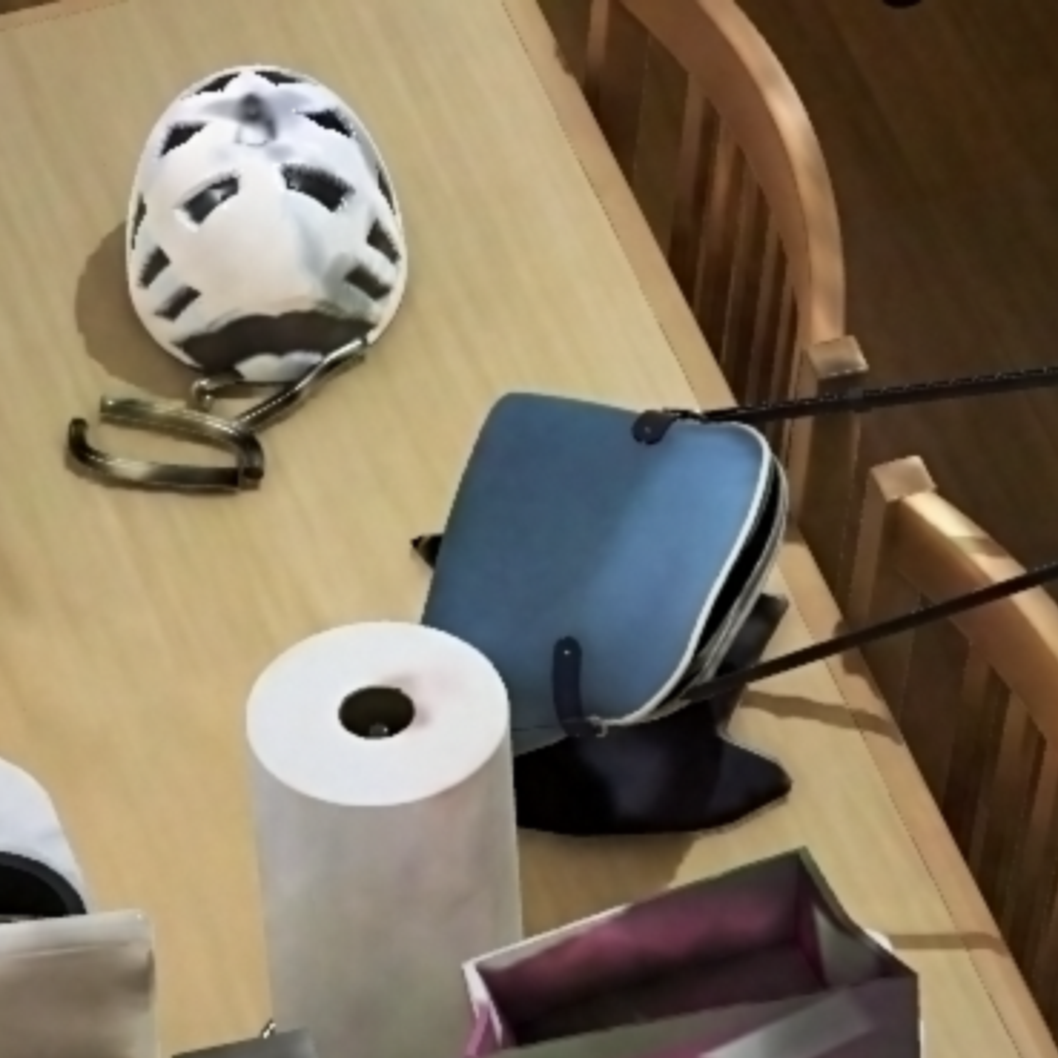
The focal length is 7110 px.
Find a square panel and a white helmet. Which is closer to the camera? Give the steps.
Square panel: at (32, 1004), depth ≈ 356.8 cm
White helmet: at (273, 182), depth ≈ 438.5 cm
Depths: 356.8 < 438.5
Closer: square panel
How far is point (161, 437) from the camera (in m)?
4.41
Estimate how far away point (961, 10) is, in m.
5.86
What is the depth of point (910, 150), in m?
5.74
